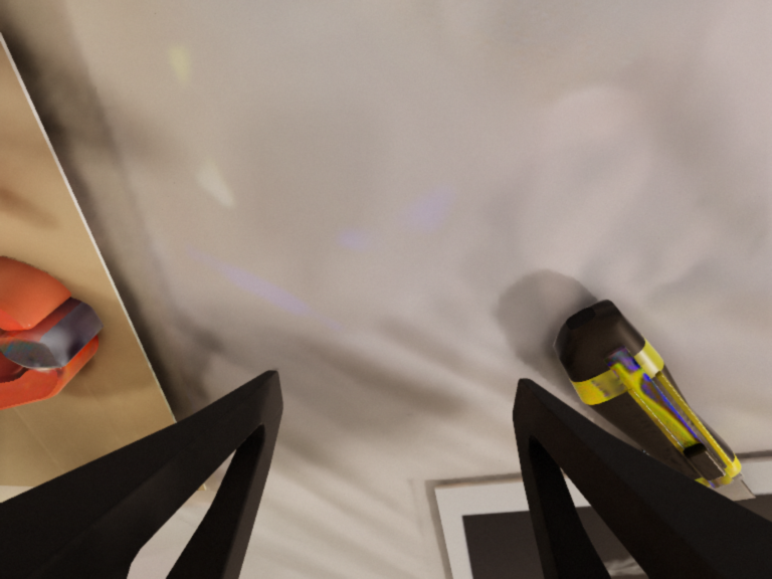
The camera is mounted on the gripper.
**Question:** Would the gripper have to move left or right to meet pixel 476,68? Use a full sentence.
**Answer:** Measured against the claw, pixel 476,68 lies right.

**Question:** Would the gripper have to move left or right to meet pixel 594,145? Use a full sentence.
**Answer:** Measured against the claw, pixel 594,145 lies right.

**Question:** Would the gripper have to move left or right to meet pixel 429,253? Use a full sentence.
**Answer:** Measured against the claw, pixel 429,253 lies right.

**Question:** What's the along-axis gap between the gripper tips and pixel 594,145? Use a full sentence.
**Answer:** The forward offset of pixel 594,145 from the gripper's fingertips along the tool axis is 62 millimetres.

